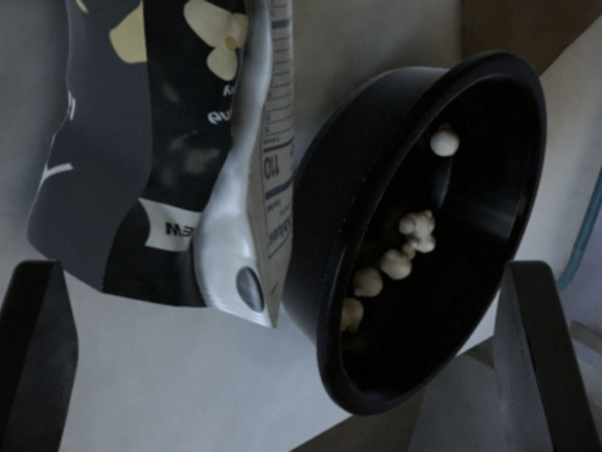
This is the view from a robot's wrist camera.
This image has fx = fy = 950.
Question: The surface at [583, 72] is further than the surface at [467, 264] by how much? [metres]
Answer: 0.121

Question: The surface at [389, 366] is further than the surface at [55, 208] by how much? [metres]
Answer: 0.200

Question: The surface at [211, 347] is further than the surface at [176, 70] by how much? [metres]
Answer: 0.166

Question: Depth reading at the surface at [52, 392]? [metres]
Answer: 0.140

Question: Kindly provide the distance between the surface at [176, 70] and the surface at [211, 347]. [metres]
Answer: 0.191

